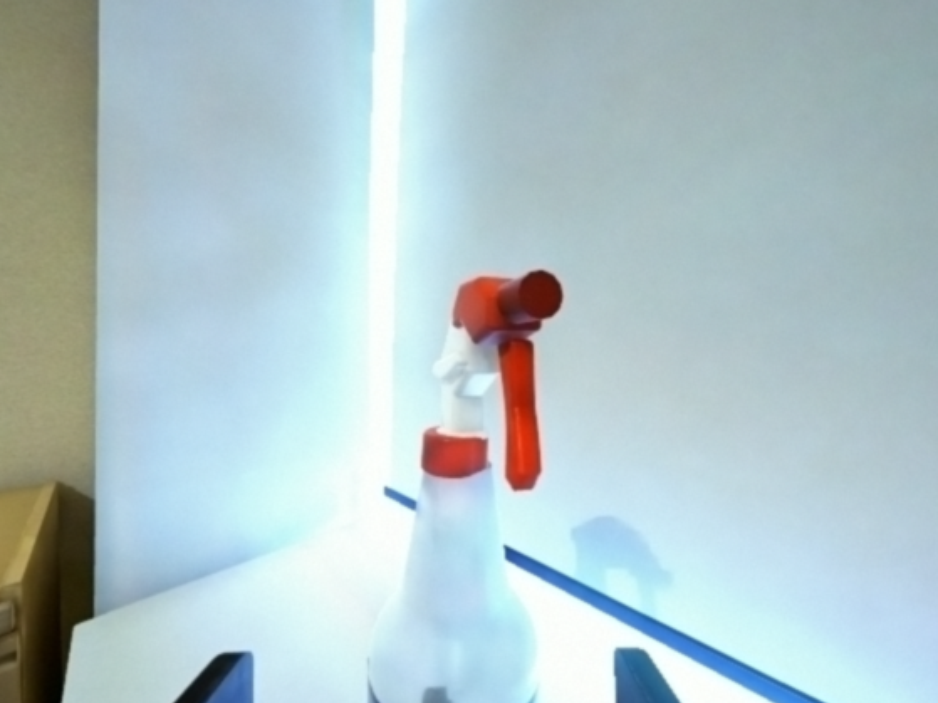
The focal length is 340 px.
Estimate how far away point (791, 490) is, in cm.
24.4
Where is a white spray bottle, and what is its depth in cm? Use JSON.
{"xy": [482, 683], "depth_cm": 13.3}
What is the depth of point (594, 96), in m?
0.347
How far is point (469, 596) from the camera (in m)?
0.143
